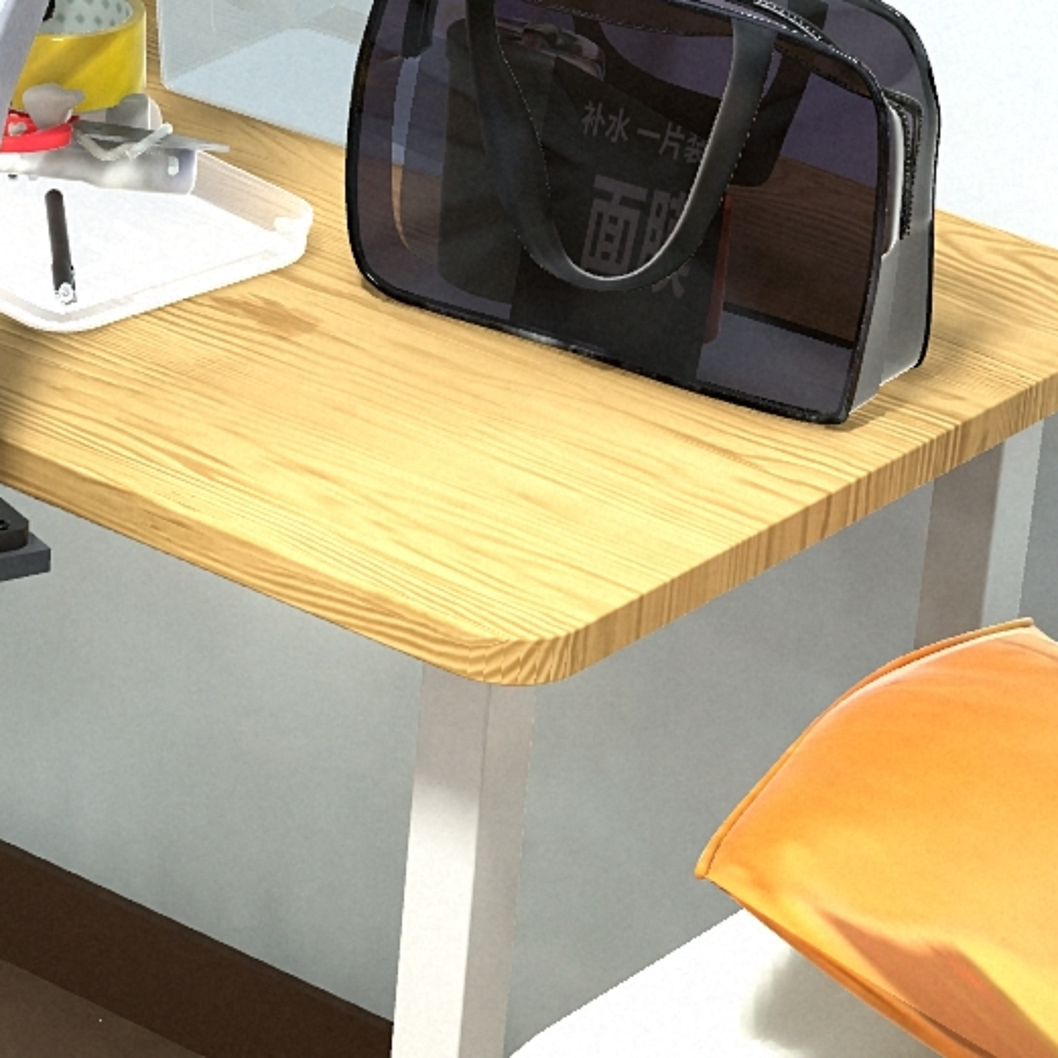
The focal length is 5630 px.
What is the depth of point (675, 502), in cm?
269.1
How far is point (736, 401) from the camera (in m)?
2.792
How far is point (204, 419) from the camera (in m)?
2.749
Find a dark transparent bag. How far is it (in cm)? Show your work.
Location: (537, 155)
Edge pixels: (353, 73), (933, 234)
Apparent size = √((933 − 353)² + (234 − 73)²) = 602 px
True size ≈ 30.8 cm
Distance = focal length × true size / apparent size = 5630 × 30.8 / 602 = 288.0 cm
